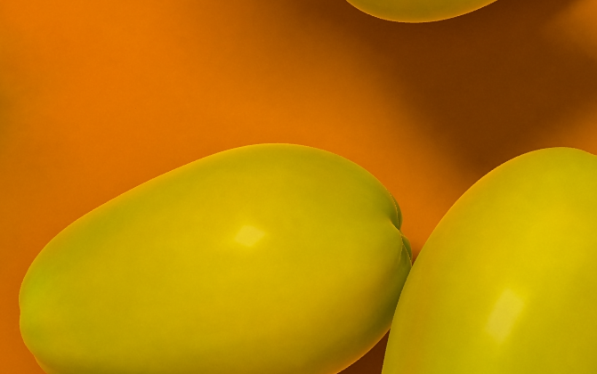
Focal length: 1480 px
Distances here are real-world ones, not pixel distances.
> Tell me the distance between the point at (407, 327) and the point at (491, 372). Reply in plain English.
~2.6 centimeters
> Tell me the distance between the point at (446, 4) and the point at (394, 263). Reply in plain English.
~9.3 centimeters
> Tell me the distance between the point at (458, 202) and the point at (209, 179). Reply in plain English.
~6.3 centimeters
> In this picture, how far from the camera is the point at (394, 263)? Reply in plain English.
The depth is 37.4 centimeters.
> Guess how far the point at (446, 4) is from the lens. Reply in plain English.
43.0 centimeters, roughly.
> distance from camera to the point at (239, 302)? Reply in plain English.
About 36.2 centimeters.
